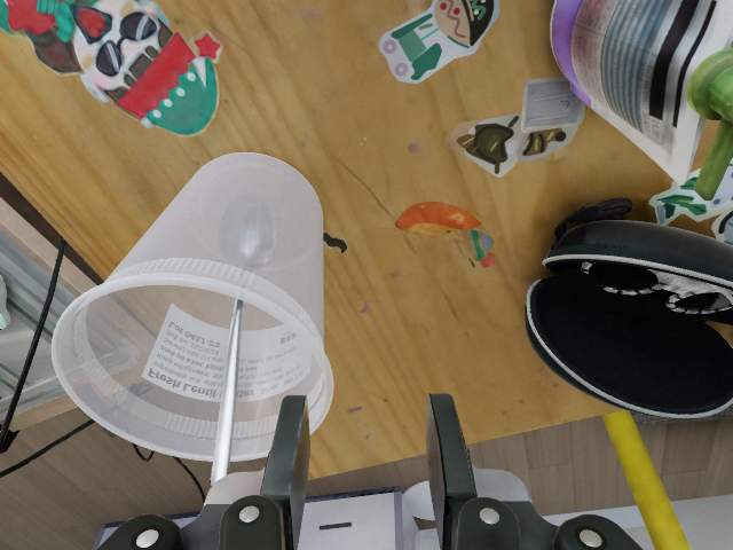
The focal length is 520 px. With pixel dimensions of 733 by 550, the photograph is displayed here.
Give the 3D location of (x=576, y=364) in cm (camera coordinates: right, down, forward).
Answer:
(14.2, 6.1, 35.1)

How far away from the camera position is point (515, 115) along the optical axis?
28.7 centimetres

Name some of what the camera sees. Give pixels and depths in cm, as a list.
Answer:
- barrier post (657, 529): 102.7 cm
- silver spoon (223, 429): 25.7 cm
- black oval case (613, 352): 36.6 cm

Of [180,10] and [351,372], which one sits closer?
[180,10]

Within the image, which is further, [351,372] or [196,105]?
[351,372]

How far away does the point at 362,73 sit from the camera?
0.902 ft

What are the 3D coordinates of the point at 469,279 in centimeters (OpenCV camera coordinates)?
(7.1, 0.3, 36.0)

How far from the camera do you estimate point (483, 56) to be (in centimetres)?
26.8

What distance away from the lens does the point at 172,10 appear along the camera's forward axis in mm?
257

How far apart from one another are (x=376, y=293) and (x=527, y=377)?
5.98 inches

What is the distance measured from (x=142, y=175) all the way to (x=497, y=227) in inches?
8.76

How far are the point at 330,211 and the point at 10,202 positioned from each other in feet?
1.795

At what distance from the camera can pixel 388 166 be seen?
12.12 inches

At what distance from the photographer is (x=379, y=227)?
0.335 metres

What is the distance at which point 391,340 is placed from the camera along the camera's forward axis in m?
0.399

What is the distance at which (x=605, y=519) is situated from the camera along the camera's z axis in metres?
0.103

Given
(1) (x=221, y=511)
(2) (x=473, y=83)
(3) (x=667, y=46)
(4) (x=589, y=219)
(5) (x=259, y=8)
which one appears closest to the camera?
(1) (x=221, y=511)

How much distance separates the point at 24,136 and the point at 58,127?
0.023 m
